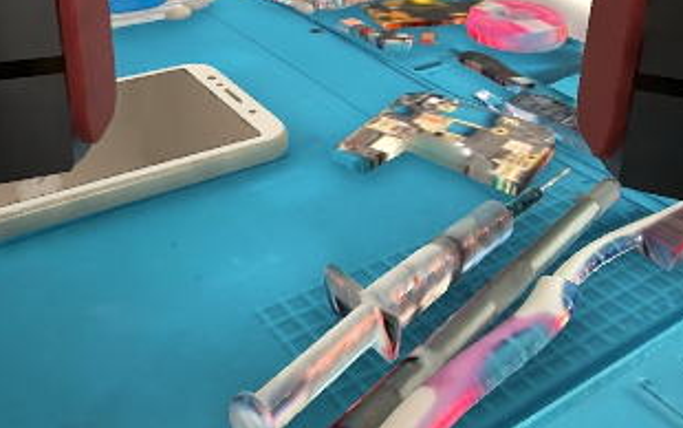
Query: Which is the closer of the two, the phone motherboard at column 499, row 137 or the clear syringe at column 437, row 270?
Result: The clear syringe
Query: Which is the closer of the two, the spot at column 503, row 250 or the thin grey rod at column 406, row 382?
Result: The thin grey rod at column 406, row 382
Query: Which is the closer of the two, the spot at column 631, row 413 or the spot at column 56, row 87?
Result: The spot at column 56, row 87
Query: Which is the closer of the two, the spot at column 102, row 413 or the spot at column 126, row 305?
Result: The spot at column 102, row 413
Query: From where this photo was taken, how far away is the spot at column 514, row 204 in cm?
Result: 23 centimetres
